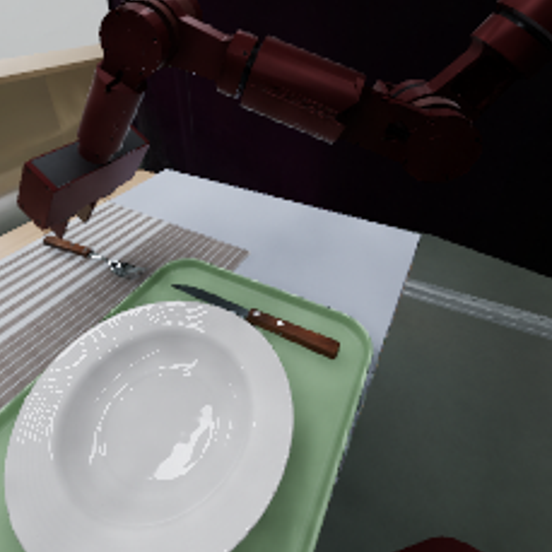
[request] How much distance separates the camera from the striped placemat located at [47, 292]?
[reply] Approx. 44.7 centimeters
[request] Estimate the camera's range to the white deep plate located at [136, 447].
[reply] Approx. 32.0 centimeters
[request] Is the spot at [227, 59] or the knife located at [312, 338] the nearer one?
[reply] The spot at [227, 59]
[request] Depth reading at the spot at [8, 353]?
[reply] Approx. 38.3 centimeters
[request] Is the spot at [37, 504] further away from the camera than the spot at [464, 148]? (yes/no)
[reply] No
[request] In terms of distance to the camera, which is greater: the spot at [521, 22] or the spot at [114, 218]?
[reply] The spot at [114, 218]
